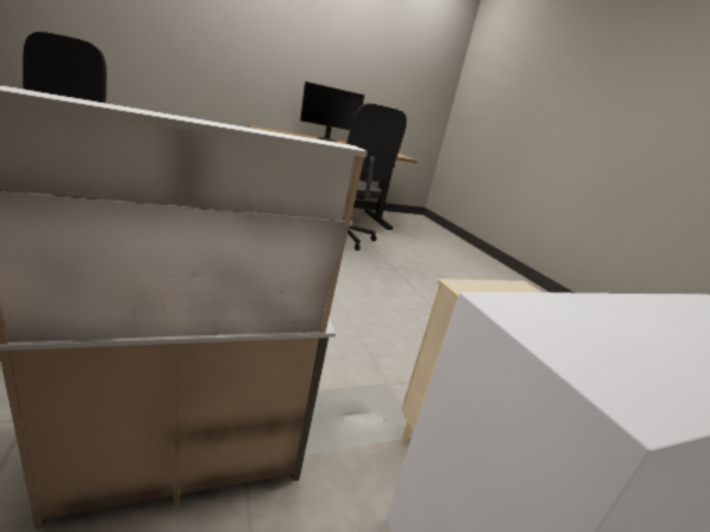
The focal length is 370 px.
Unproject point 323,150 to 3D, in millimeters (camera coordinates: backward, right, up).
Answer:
(-720, -60, 224)

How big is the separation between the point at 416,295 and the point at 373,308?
0.410 metres

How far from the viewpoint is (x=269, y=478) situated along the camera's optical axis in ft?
3.578

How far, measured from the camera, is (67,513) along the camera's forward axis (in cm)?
87.7

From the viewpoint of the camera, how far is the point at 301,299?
0.851 metres

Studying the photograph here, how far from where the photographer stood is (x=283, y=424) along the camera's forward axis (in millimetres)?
991

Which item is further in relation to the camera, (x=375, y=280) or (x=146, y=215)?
(x=375, y=280)

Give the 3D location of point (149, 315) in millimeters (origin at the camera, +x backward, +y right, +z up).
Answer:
(-748, -414, -99)

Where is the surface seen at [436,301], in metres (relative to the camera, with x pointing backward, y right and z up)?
(-1.141, 0.249, -0.109)

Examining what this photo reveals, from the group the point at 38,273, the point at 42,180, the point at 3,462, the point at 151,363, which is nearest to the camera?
the point at 42,180

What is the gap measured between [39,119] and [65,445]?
67.1 centimetres

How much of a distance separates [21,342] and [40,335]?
0.032m

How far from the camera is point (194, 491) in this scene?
3.228 ft

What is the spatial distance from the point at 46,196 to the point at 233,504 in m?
0.875

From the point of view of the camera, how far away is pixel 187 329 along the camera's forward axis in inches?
31.09

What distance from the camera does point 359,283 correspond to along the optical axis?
2476 millimetres

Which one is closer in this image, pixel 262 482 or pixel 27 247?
pixel 27 247

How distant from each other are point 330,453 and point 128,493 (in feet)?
1.853

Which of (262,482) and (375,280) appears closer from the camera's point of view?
(262,482)

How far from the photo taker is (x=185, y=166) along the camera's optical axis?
0.657 meters

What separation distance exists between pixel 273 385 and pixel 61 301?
18.75 inches

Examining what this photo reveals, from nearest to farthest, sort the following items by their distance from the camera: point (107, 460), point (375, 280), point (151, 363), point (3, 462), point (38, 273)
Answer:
1. point (38, 273)
2. point (151, 363)
3. point (107, 460)
4. point (3, 462)
5. point (375, 280)

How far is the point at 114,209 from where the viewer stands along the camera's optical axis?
64.3cm
